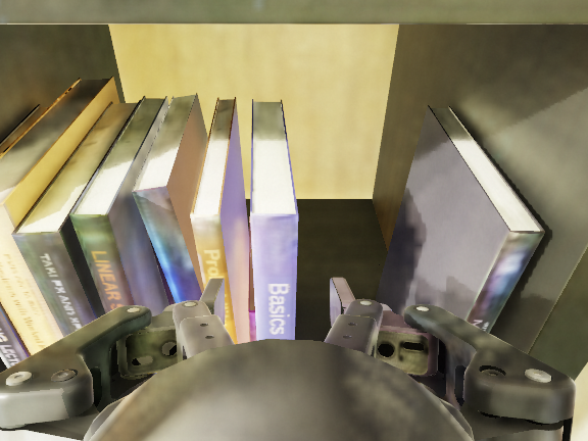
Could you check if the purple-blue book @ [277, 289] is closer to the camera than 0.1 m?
no
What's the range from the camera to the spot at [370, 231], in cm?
The camera is separated from the spot at [370, 231] by 59.8 cm.
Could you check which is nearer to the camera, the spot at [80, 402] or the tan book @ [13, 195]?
In the comparison between the spot at [80, 402] and the tan book @ [13, 195], the closer to the camera is the spot at [80, 402].
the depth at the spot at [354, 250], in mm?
The spot at [354, 250] is at a depth of 565 mm.
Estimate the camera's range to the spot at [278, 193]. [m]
The distance between the lens and the spot at [278, 193] is 0.243 m.
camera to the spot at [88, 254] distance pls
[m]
The spot at [88, 254] sits 0.241 m from the camera.
